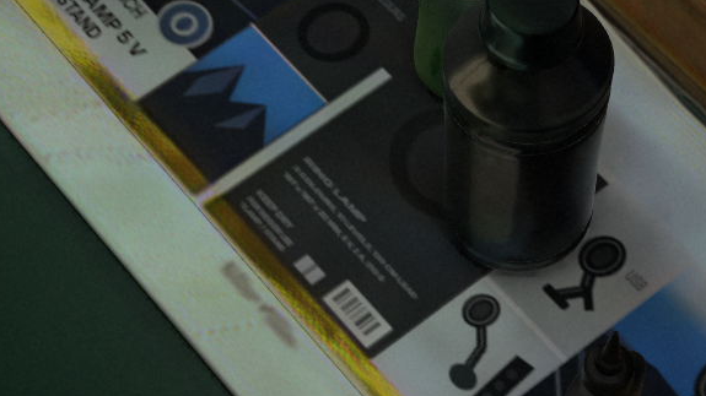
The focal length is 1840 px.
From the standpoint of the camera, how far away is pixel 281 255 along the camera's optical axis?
43.46 inches

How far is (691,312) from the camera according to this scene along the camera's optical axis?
1.074m

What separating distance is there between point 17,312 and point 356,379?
21.0cm

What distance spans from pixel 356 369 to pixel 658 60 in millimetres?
283

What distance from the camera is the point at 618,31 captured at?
1174mm

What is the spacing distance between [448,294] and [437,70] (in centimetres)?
14.1

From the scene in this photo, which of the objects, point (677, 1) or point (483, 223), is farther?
point (677, 1)

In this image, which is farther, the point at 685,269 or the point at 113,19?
the point at 113,19

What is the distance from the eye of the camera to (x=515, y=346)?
1.068 metres

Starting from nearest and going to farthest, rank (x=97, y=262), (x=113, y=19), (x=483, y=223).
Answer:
(x=483, y=223)
(x=97, y=262)
(x=113, y=19)

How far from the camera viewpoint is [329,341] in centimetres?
107.4

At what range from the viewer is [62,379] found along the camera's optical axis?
3.534ft

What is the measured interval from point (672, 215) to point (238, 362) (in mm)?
274

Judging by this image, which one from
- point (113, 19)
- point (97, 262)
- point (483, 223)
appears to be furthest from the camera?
point (113, 19)

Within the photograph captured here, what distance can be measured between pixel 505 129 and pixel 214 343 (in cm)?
23.7

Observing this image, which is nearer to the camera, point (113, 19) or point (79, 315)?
point (79, 315)

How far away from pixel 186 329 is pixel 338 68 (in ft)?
0.664

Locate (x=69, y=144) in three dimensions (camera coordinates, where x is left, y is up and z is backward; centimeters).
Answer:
(17.7, 3.4, -115.0)

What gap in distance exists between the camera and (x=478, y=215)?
1.042 m

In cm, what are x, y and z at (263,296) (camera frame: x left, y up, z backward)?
(5.3, -5.8, -109.1)

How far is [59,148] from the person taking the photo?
1.148 meters

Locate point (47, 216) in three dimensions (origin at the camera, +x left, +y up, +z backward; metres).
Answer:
(0.188, -0.011, -1.132)

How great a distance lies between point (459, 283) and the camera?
1.090 m
